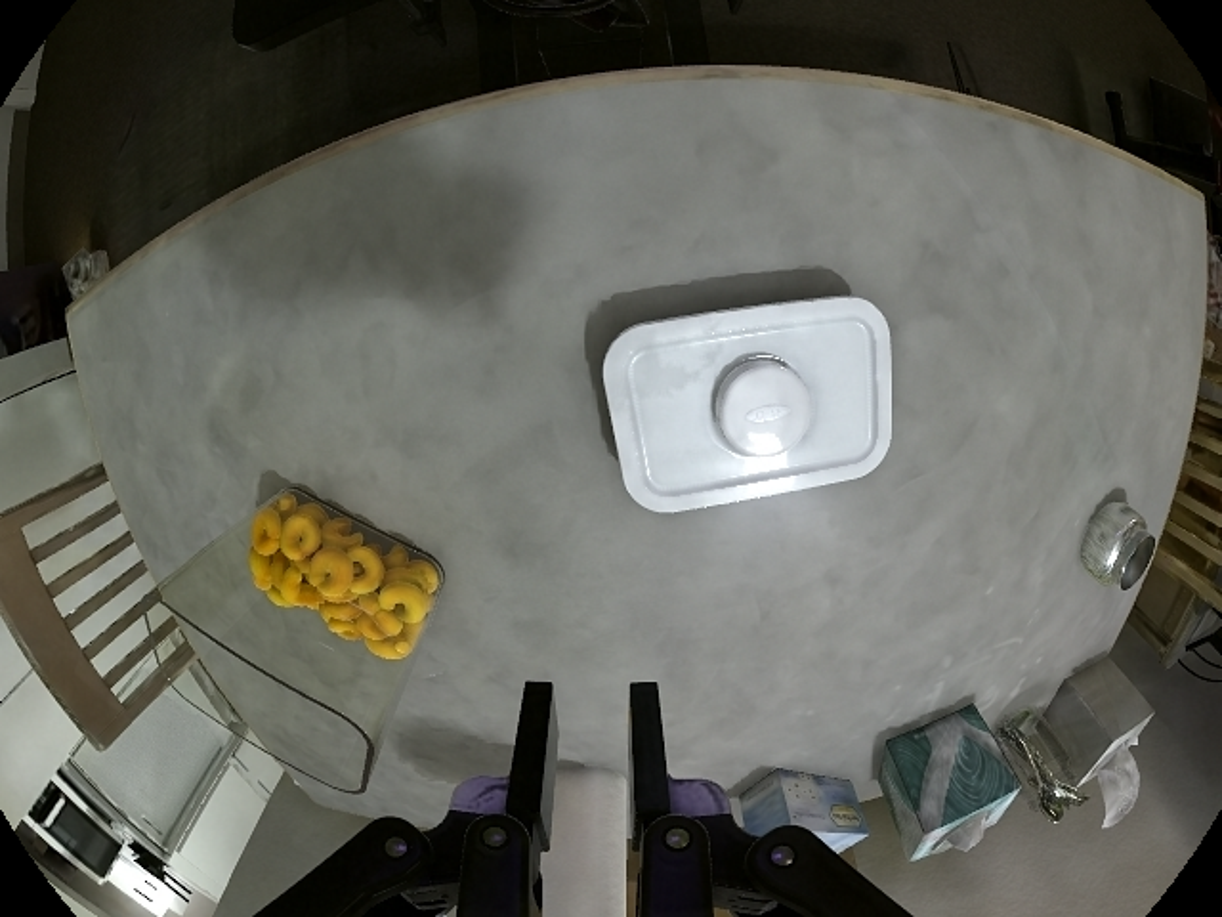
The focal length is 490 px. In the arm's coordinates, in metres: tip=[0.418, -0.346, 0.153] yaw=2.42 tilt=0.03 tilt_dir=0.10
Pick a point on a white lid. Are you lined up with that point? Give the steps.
White lid: at (678, 415)
Going straight down, the gripper lands at: (611, 444)
Error right in the picture ≈ 0.035 m
Error up in the picture ≈ 0.028 m
Picture right, in the arm's axes = (cos(yaw), sin(yaw)) = (cos(2.42), sin(2.42)) = (-0.751, 0.661)
Picture up, in the arm's axes = (-sin(yaw), cos(yaw)) = (-0.661, -0.751)
Move = error right × picture right + error up × picture up = 0.035 × (-0.751, 0.661) + 0.028 × (-0.661, -0.751) = (-0.045, 0.002) m
Target = tip + move = (0.418, -0.346) + (-0.045, 0.002) = (0.373, -0.344) m
Distance to move = √((-0.045)² + 0.002²) = 0.045 m
Lined up (within 0.02 m)? 0.045 ≥ 0.02, so no
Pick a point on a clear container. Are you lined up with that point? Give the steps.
Clear container: at (266, 621)
Going straight down, the gripper lands at: (611, 444)
Error right in the picture ≈ -0.178 m
Error up in the picture ≈ -0.052 m
Picture right, in the arm's axes = (cos(yaw), sin(yaw)) = (cos(2.42), sin(2.42)) = (-0.751, 0.661)
Picture up, in the arm's axes = (-sin(yaw), cos(yaw)) = (-0.661, -0.751)
Move = error right × picture right + error up × picture up = -0.178 × (-0.751, 0.661) + (-0.052) × (-0.661, -0.751) = (0.168, -0.079) m
Target = tip + move = (0.418, -0.346) + (0.168, -0.079) = (0.586, -0.425) m
Distance to move = √(0.168² + (-0.079)²) = 0.186 m
Lined up (within 0.02 m)? 0.186 ≥ 0.02, so no
